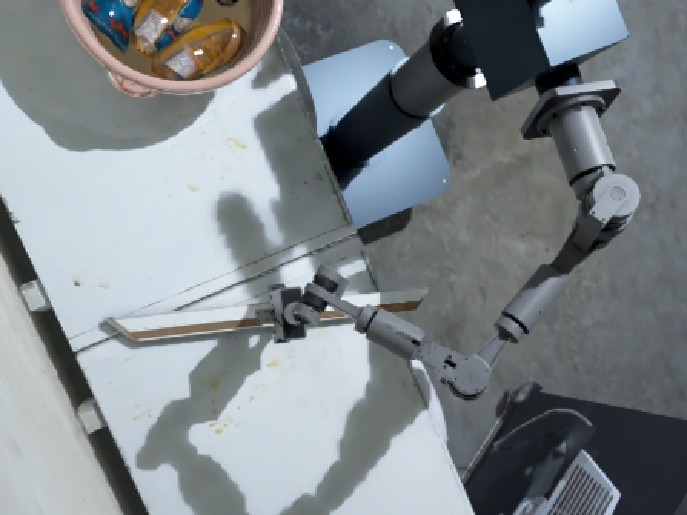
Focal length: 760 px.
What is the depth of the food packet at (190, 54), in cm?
152.8
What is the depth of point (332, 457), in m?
1.650
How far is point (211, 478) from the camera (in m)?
1.576
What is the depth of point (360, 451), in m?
1.668
